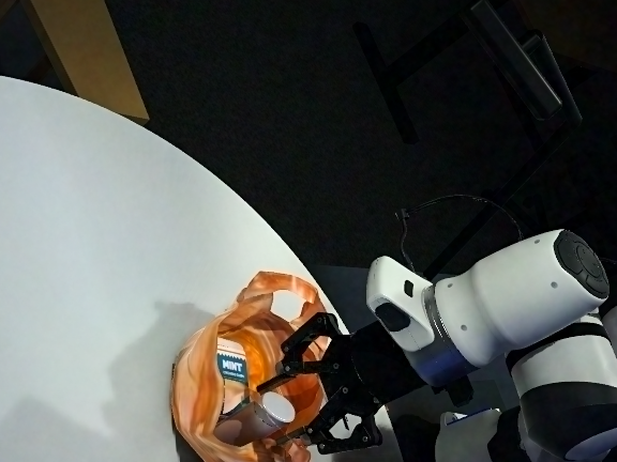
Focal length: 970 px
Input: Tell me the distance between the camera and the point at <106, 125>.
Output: 1188 mm
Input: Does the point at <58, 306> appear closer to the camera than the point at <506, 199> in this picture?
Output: Yes
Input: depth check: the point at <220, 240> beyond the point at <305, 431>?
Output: Yes
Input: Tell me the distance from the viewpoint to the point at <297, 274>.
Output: 1307 mm
